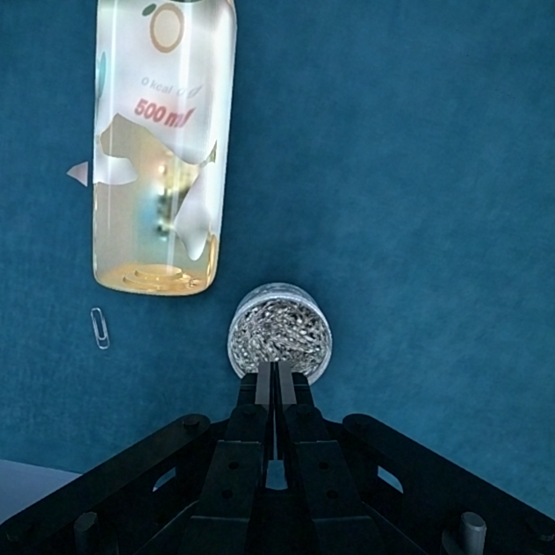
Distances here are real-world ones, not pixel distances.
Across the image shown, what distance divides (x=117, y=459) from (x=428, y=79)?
239 millimetres

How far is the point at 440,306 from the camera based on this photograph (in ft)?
0.81

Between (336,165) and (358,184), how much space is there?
0.02m

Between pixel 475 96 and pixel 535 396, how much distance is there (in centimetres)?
20.3

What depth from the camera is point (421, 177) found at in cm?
22.9

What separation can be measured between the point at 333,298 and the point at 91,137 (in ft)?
0.58

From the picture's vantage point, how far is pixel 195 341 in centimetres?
24.9

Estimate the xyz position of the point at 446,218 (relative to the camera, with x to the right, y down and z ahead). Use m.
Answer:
(0.105, -0.037, 0.235)

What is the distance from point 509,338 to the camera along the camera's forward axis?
0.837 feet

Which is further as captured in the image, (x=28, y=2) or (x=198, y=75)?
(x=28, y=2)

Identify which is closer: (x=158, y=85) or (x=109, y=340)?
(x=158, y=85)

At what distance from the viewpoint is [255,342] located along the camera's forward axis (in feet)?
0.73

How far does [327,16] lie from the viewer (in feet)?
0.68

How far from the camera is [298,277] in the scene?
24.1 cm

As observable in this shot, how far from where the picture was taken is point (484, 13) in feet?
0.69

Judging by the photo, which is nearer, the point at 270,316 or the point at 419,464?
the point at 419,464

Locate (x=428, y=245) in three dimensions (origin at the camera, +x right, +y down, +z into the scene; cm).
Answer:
(9.5, -2.0, 23.9)

